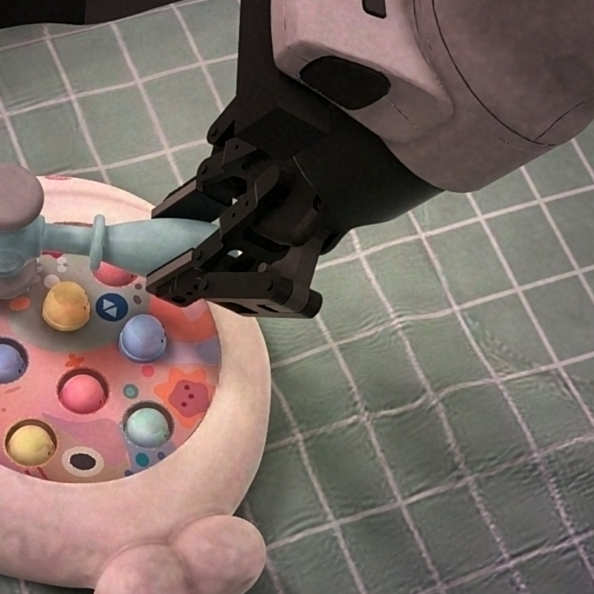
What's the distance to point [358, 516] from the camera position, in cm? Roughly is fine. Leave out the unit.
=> 81
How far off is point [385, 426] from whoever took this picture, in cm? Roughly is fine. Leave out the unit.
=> 84
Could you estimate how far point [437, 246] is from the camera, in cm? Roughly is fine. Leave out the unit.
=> 90
